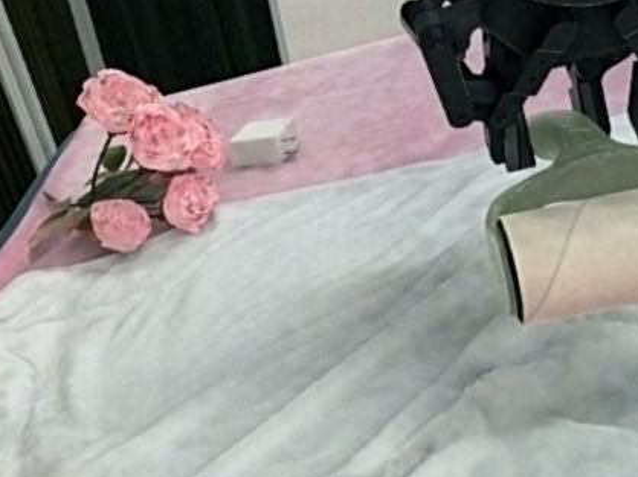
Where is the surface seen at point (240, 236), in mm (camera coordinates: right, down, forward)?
(-61, -2, 684)

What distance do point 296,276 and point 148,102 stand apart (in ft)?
0.67

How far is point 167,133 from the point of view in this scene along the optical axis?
69.1 centimetres

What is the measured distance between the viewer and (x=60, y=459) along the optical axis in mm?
476

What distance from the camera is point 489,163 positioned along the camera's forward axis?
686mm

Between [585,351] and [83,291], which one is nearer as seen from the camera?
[585,351]

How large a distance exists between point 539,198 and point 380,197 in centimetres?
30.2

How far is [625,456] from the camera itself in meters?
0.39

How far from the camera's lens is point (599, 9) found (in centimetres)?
35.7

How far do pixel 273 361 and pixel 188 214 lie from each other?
22.5cm

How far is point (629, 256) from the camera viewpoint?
13.12 inches

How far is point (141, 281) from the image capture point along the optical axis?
0.67 m

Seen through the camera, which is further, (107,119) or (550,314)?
(107,119)

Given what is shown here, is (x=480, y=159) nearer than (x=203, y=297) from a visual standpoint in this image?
No

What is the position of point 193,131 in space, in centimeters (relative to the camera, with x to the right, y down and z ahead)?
(-10.3, -8.7, 71.6)

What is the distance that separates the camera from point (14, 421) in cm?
52.2

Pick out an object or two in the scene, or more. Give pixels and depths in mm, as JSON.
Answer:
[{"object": "white charger plug", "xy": [275, 140], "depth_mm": 811}, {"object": "pink artificial roses", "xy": [193, 139], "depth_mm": 714}]
